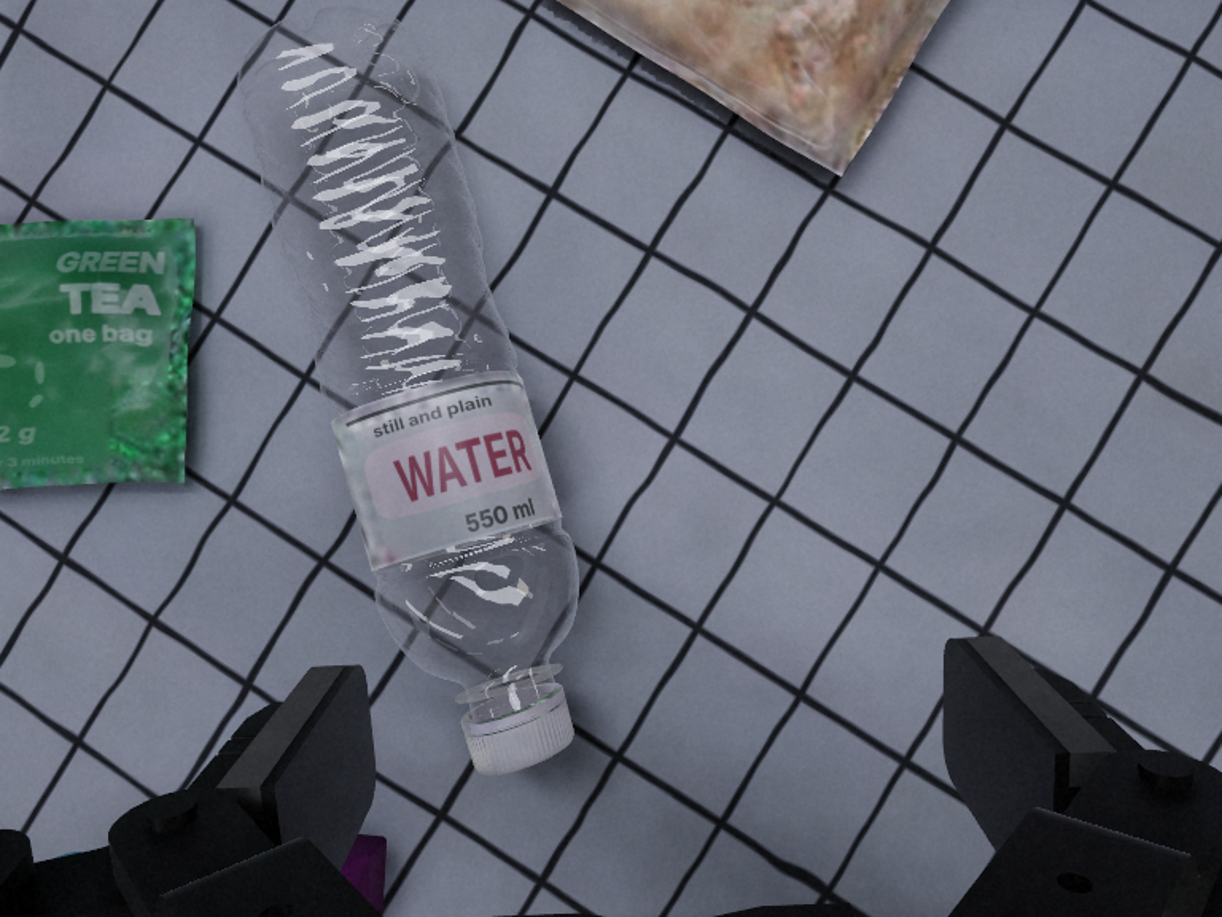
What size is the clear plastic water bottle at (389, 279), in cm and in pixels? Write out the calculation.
Physical size ~ 20.1 cm
Edges: (313, 16), (514, 711)
Size in the image = sqrt((514 - 313)**2 + (711 - 16)**2) = 723 px
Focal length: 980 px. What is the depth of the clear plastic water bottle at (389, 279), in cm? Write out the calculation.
Distance from the camera = focal length * physical size / size in the image = 980 * 20.1 / 723 = 27.2 cm
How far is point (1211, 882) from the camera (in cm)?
8.7
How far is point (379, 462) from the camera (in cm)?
26.6
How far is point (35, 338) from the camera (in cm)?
32.1
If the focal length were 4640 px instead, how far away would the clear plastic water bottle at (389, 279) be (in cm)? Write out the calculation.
Distance from the camera = focal length * physical size / size in the image = 4640 * 20.1 / 723 = 129.0 cm
